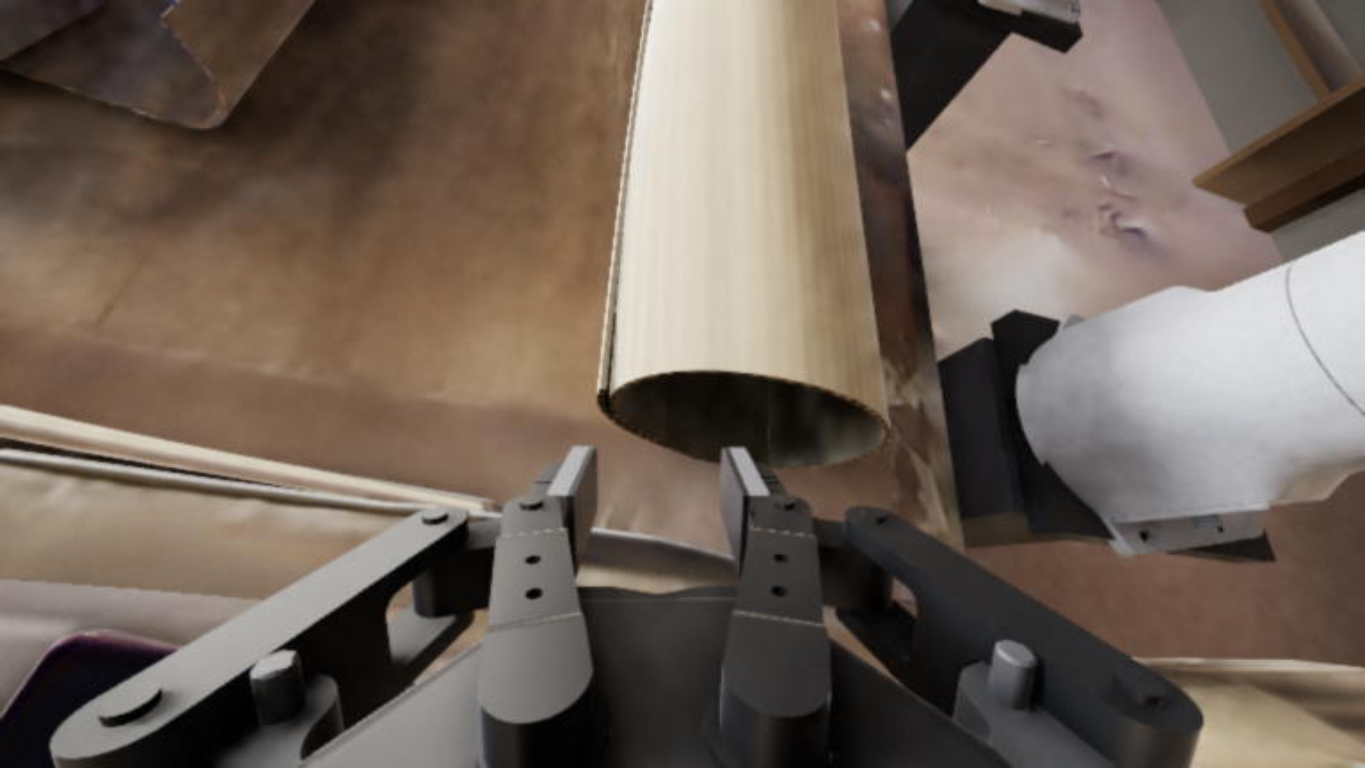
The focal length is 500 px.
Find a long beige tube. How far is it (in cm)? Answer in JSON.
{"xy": [754, 310], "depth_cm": 18.0}
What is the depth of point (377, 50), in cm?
34.0
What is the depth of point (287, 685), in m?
0.064
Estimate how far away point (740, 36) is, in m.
0.238
